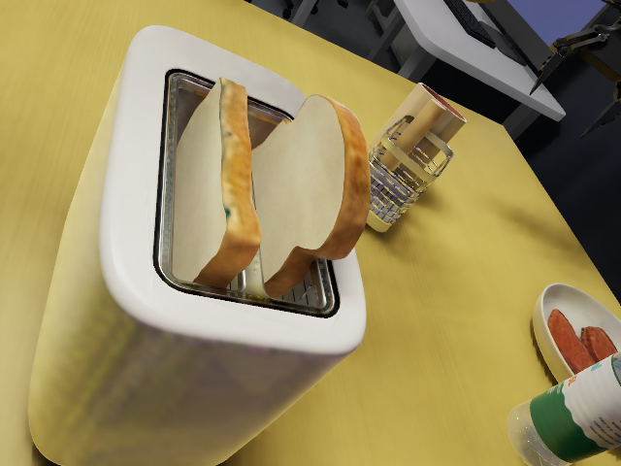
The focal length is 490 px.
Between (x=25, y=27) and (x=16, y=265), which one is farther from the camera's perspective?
(x=25, y=27)

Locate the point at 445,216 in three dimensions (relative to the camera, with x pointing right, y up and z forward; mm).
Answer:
(194, 24, 699)

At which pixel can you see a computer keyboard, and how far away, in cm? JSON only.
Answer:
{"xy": [469, 18], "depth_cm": 161.9}

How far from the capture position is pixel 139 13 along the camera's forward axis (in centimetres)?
62.6

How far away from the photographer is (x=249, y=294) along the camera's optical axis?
0.679ft

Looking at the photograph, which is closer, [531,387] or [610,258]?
[531,387]

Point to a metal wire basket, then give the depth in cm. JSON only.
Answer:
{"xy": [386, 212], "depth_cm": 60.7}

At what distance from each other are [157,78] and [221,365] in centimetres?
16.0

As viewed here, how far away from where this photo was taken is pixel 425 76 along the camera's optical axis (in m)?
2.301

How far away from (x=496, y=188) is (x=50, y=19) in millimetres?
711

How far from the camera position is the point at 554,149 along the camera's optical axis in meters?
1.579

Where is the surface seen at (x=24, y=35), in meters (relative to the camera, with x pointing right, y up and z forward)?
(-0.286, 0.198, 0.488)

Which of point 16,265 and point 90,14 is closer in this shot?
point 16,265

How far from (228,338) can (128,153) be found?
9.6 centimetres

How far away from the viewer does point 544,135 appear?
163.2 cm

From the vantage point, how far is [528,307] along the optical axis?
65.2 centimetres

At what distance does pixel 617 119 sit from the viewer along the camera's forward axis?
1.410m

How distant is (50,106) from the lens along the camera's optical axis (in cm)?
44.5

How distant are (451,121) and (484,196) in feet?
0.822
